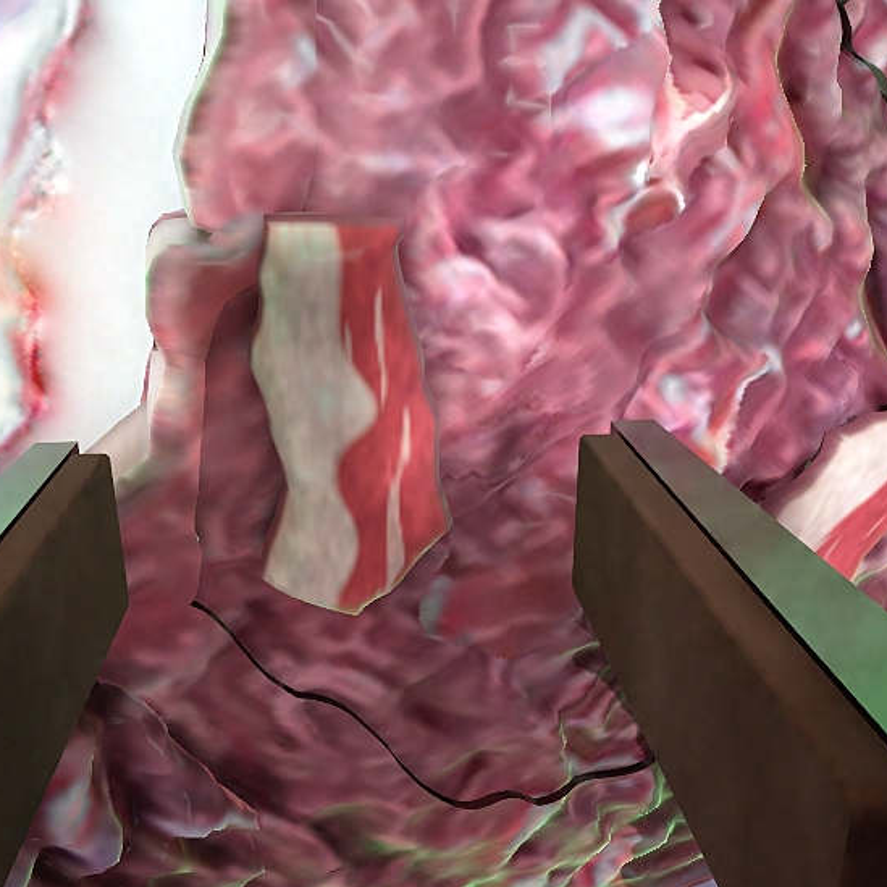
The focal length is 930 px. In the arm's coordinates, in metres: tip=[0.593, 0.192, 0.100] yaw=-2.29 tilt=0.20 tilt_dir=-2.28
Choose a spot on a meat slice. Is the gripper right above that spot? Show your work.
Meat slice: at (332, 315)
Where the gripper would land: (291, 412)
Gap right in the picture: about 0.006 m
Gap up in the picture: about 0.012 m
Picture right, in the arm's axes = (cos(yaw), sin(yaw)) = (cos(-2.29), sin(-2.29)) = (-0.659, -0.752)
Picture up, in the arm's axes = (-sin(yaw), cos(yaw)) = (0.752, -0.659)
Move = gap right * picture right + gap up * picture up = 0.006 * (-0.659, -0.752) + 0.012 * (0.752, -0.659) = (0.005, -0.012) m
New position = tip + move = (0.593, 0.192) + (0.005, -0.012) = (0.598, 0.180) m
Length of the move = sqrt(0.005^2 + (-0.012)^2) = 0.013 m
Lined up (within 0.02 m)? 0.013 < 0.02, so yes
